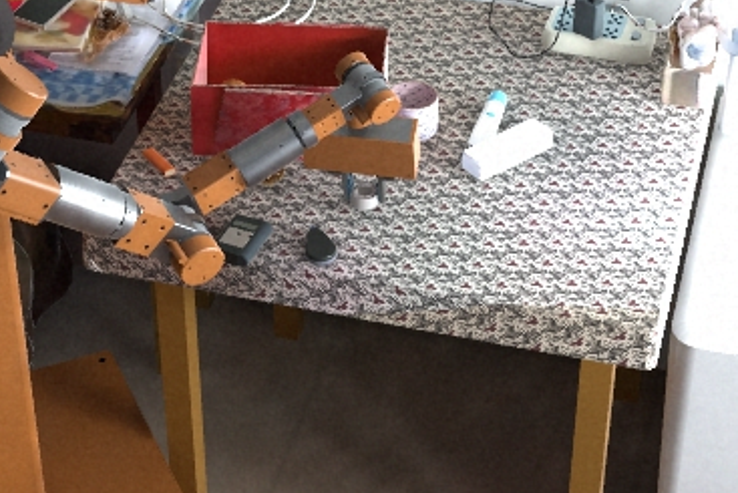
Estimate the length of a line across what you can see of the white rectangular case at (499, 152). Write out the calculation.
Physical span ≈ 14.8 cm
Opposite edges: (464, 169), (550, 128)
Span in the image = √((550 − 464)² + (169 − 128)²) = 95 px
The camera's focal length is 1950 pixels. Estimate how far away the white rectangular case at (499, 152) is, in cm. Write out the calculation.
Distance = focal length × physical span ÷ span in the image = 1950 × 14.8 ÷ 95 = 303.8 cm
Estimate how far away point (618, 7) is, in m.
3.127
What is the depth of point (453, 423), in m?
3.505
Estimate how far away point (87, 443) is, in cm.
314.0
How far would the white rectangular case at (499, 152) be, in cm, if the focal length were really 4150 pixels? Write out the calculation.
Distance = focal length × physical span ÷ span in the image = 4150 × 14.8 ÷ 95 = 646.5 cm
